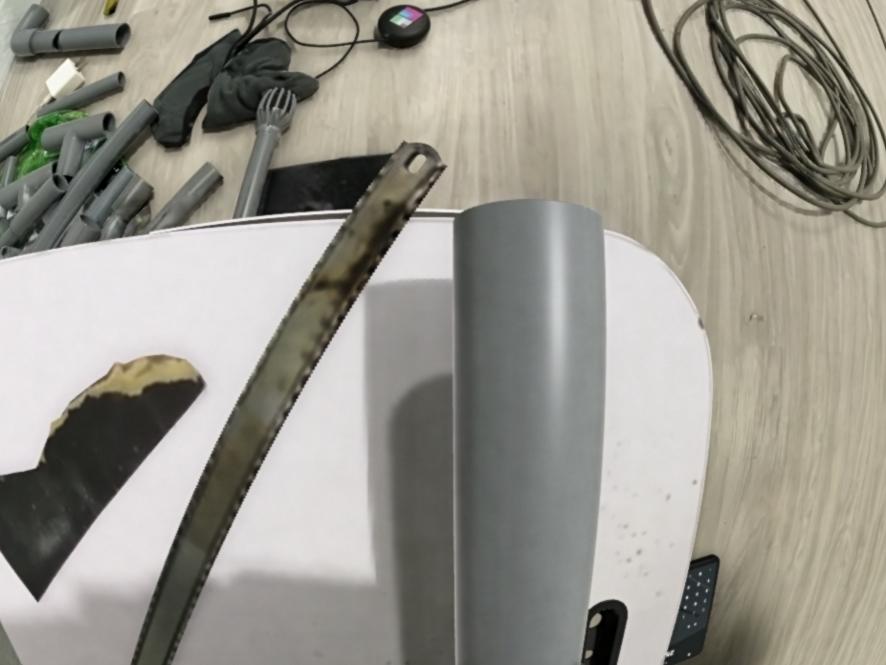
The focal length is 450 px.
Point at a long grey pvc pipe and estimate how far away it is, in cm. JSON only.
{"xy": [524, 367], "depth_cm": 8.0}
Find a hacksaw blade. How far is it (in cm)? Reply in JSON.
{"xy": [176, 608], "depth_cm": 14.1}
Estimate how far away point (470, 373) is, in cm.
8.6
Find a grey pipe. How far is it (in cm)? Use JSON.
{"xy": [161, 222], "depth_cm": 33.7}
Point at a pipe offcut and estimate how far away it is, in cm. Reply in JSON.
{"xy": [61, 103], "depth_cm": 30.5}
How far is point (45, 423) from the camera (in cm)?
13.0
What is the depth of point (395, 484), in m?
0.152
